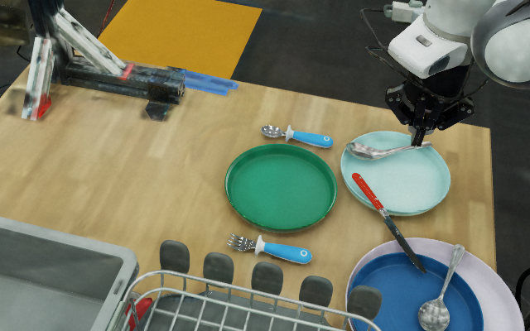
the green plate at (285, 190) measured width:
7.3 inches.
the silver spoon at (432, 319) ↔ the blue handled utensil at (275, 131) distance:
16.8 inches.
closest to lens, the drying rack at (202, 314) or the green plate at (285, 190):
The drying rack.
